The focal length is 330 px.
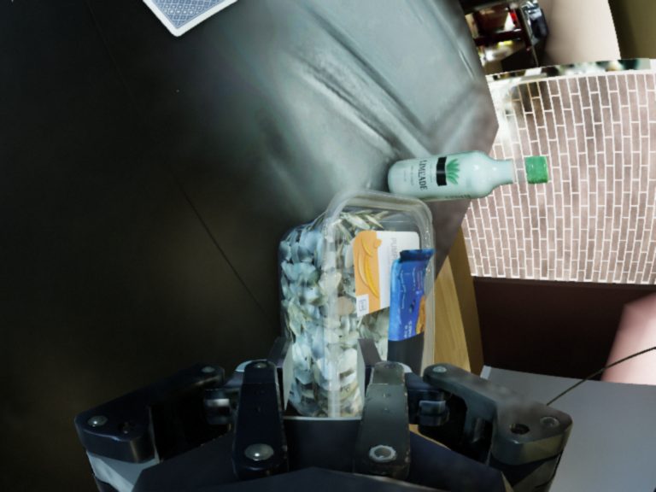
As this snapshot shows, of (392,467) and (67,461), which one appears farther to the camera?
(67,461)

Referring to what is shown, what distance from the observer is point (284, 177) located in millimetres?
236

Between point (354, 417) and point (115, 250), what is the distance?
14.3 cm

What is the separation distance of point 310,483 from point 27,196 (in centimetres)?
17.3

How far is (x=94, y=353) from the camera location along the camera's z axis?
0.136 meters

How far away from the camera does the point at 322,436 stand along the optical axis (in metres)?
0.073

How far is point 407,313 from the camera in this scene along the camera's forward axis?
0.216 metres

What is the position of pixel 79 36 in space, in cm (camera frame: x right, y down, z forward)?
(-13.8, -11.6, 11.8)

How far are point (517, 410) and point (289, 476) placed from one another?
0.076 m

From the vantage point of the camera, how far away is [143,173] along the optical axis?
6.23 inches

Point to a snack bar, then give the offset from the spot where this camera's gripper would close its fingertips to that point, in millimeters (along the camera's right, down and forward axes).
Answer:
(412,330), offset (61, 3, 61)

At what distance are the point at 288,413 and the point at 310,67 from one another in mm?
290

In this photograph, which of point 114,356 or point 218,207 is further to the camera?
point 218,207

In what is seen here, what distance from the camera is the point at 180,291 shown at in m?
0.177

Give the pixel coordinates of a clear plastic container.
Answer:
[316,398]

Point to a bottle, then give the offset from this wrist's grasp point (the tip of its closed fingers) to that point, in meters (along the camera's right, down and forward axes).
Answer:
(475,169), offset (0.137, -0.126, 0.116)

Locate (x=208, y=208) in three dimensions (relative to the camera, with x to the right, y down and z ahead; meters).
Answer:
(-0.073, -0.023, 0.191)

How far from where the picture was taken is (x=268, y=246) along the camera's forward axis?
0.742 ft

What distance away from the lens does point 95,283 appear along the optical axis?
139mm
